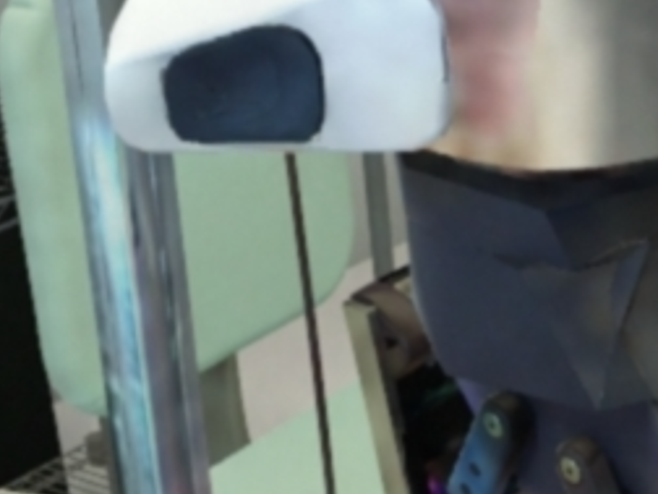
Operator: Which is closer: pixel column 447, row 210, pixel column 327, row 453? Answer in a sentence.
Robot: Pixel column 447, row 210 is nearer the lens.
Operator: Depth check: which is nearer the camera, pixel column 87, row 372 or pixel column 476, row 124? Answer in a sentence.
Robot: Pixel column 476, row 124 is nearer the lens.
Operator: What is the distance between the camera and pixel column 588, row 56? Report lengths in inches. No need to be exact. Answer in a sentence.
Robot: The camera is 14 in from pixel column 588, row 56.
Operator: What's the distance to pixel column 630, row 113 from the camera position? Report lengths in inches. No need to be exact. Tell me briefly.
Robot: About 14 in from the camera.
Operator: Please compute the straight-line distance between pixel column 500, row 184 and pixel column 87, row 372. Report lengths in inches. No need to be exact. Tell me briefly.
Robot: Around 58 in.
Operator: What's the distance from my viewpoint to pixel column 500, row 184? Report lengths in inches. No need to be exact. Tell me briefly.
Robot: 15 in or so.
